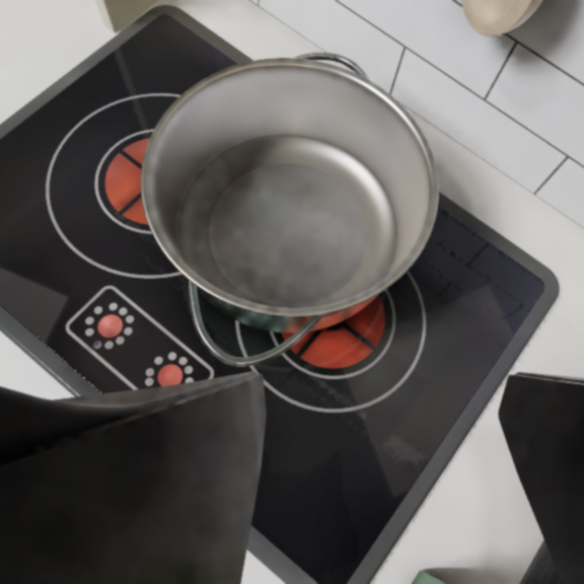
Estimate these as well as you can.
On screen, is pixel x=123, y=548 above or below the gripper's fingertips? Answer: Below.
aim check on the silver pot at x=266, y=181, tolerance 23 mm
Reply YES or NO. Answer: NO.
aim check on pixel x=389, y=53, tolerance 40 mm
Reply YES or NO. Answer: YES.
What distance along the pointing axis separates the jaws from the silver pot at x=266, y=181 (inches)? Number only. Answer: 7.2
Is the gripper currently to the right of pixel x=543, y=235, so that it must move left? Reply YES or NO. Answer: NO.
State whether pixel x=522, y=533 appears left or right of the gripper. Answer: right
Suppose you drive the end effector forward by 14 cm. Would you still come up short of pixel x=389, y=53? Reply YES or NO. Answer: YES.
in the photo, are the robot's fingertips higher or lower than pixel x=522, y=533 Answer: Higher.
